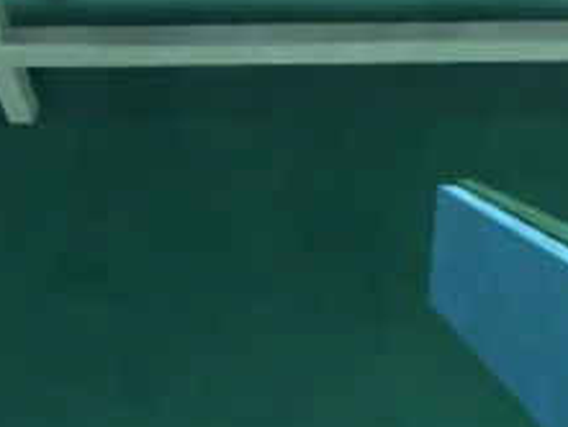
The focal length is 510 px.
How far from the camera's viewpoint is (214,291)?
638 millimetres

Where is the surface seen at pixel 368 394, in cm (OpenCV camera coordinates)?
(7.6, 18.1, 61.9)

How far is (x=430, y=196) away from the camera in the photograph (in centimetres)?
75.3

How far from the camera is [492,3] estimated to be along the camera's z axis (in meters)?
0.982

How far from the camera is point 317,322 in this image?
0.644 meters

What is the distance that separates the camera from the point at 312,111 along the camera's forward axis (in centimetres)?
79.5

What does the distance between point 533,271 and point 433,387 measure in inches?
23.44

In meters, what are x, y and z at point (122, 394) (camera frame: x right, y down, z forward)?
(-0.183, 0.186, 0.569)

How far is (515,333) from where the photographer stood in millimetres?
81

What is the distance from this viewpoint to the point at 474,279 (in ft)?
0.295

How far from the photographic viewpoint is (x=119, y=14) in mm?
839

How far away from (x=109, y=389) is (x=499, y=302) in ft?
1.841

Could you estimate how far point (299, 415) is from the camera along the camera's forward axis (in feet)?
1.954

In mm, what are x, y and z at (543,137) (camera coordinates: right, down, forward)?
(366, -127, 836)
